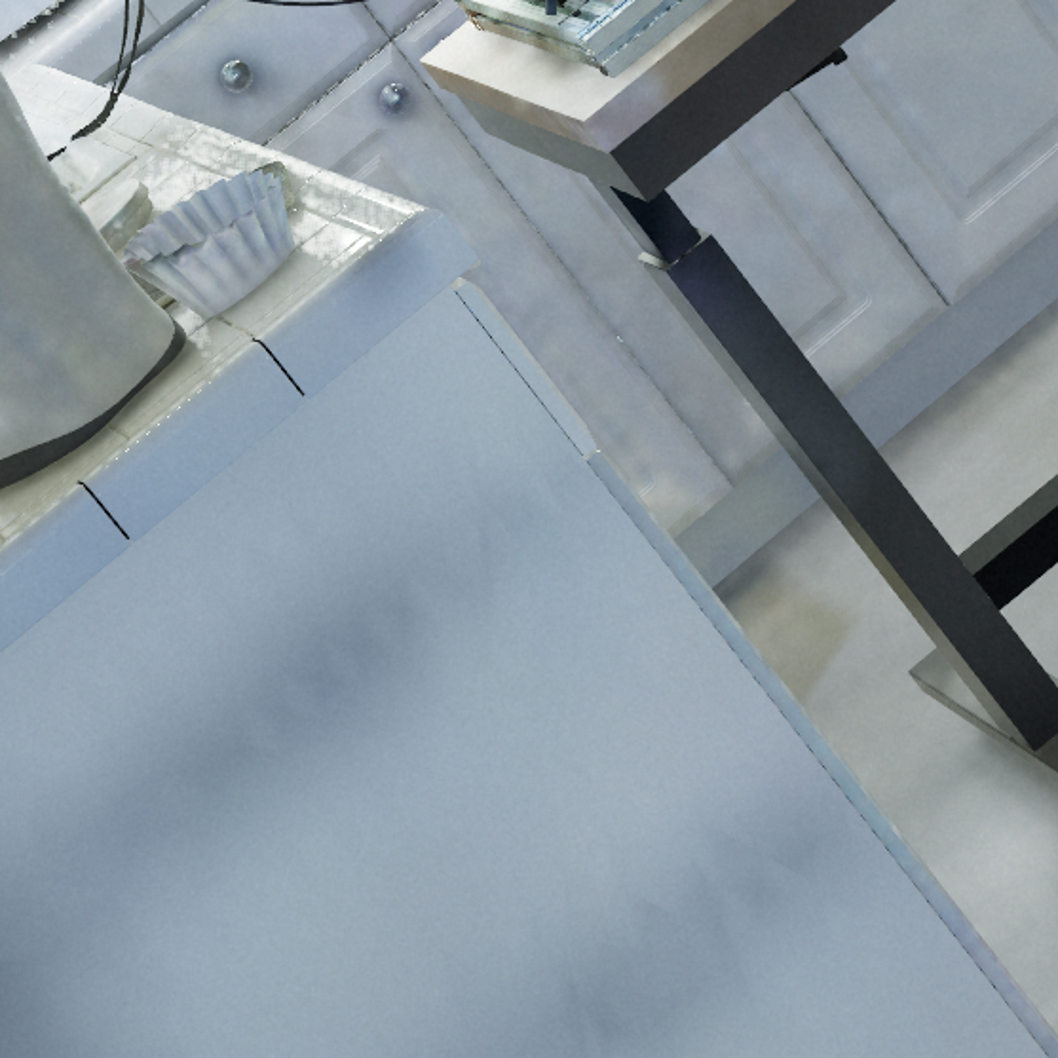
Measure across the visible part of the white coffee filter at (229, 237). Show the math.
Real span ≈ 11.1 cm
Edge pixels: (154, 286), (284, 203)
Apparent span = sqrt((284 - 154)^2 + (286 - 203)^2) = 154 px
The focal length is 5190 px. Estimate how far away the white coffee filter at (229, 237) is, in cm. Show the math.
Distance = focal length * real span / apparent span = 5190 * 11.1 / 154 = 374.1 cm
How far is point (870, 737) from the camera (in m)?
4.960
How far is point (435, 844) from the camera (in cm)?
368.0
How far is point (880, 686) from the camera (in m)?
5.056
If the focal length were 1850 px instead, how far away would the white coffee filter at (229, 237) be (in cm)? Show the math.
Distance = focal length * real span / apparent span = 1850 * 11.1 / 154 = 133.3 cm
